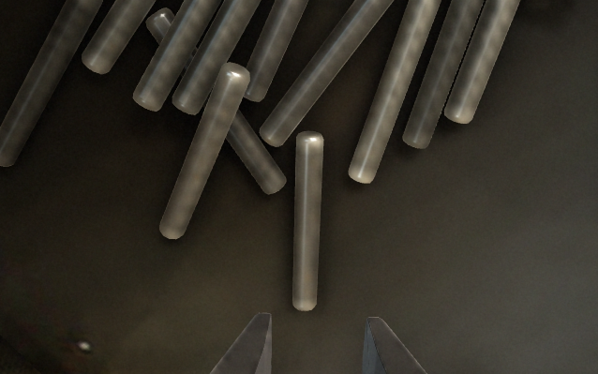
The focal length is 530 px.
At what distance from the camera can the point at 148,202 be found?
15.1 centimetres

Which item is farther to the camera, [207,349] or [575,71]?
[207,349]

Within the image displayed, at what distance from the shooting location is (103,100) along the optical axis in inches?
5.52

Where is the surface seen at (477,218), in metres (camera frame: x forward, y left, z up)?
(0.151, -0.051, -0.009)

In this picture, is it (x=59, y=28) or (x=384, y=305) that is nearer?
(x=59, y=28)

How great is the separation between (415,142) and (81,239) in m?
0.100

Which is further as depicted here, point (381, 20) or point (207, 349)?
point (207, 349)

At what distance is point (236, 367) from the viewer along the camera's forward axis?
0.084m

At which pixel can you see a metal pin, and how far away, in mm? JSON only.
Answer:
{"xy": [311, 187], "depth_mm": 141}

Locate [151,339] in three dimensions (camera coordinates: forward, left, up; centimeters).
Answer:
(17.0, 4.7, -4.9)

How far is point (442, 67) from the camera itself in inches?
5.04

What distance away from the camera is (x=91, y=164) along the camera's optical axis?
0.483 feet

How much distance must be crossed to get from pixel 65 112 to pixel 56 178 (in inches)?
0.79

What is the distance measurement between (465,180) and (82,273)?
116 mm

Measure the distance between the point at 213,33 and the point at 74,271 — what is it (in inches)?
3.42

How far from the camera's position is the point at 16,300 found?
0.165 metres

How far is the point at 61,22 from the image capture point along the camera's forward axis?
126 mm

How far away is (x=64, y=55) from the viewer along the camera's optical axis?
0.130 meters
